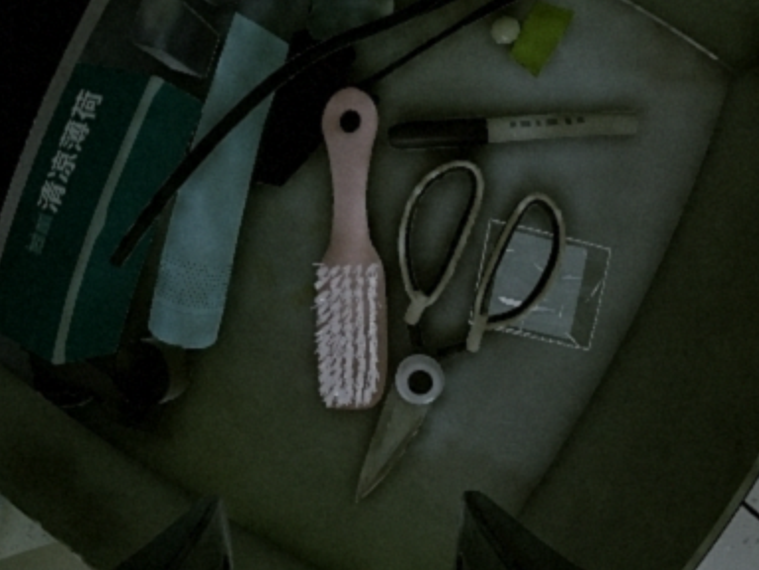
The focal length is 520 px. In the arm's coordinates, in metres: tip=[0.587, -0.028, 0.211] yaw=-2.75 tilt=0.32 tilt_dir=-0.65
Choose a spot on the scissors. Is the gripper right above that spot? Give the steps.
Scissors: at (396, 412)
Where the gripper would land: (393, 360)
Error right in the image: about 0.002 m
Error up in the image: about -0.024 m
Image right, in the arm's axes = (cos(yaw), sin(yaw)) = (cos(-2.75), sin(-2.75)) = (-0.924, -0.382)
Image up, in the arm's axes = (-sin(yaw), cos(yaw)) = (0.382, -0.924)
Move = error right * image right + error up * image up = 0.002 * (-0.924, -0.382) + (-0.024) * (0.382, -0.924) = (-0.011, 0.021) m
New position = tip + move = (0.587, -0.028) + (-0.011, 0.021) = (0.576, -0.007) m
Length of the move = sqrt((-0.011)^2 + 0.021^2) = 0.024 m
Lined up (within 0.02 m)? 0.024 >= 0.02, so no
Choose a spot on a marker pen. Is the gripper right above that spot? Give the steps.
Marker pen: at (570, 121)
Where the gripper would land: (393, 360)
Error right in the image: about 0.090 m
Error up in the image: about 0.120 m
Image right, in the arm's axes = (cos(yaw), sin(yaw)) = (cos(-2.75), sin(-2.75)) = (-0.924, -0.382)
Image up, in the arm's axes = (-sin(yaw), cos(yaw)) = (0.382, -0.924)
Move = error right * image right + error up * image up = 0.090 * (-0.924, -0.382) + 0.120 * (0.382, -0.924) = (-0.037, -0.145) m
New position = tip + move = (0.587, -0.028) + (-0.037, -0.145) = (0.550, -0.173) m
Length of the move = sqrt((-0.037)^2 + (-0.145)^2) = 0.150 m
Lined up (within 0.02 m)? 0.150 >= 0.02, so no
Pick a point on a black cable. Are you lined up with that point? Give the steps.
Black cable: at (250, 105)
Where the gripper would land: (393, 360)
Error right in the image: about -0.057 m
Error up in the image: about 0.120 m
Image right, in the arm's axes = (cos(yaw), sin(yaw)) = (cos(-2.75), sin(-2.75)) = (-0.924, -0.382)
Image up, in the arm's axes = (-sin(yaw), cos(yaw)) = (0.382, -0.924)
Move = error right * image right + error up * image up = -0.057 * (-0.924, -0.382) + 0.120 * (0.382, -0.924) = (0.099, -0.089) m
New position = tip + move = (0.587, -0.028) + (0.099, -0.089) = (0.686, -0.117) m
Length of the move = sqrt(0.099^2 + (-0.089)^2) = 0.133 m
Lined up (within 0.02 m)? 0.133 >= 0.02, so no
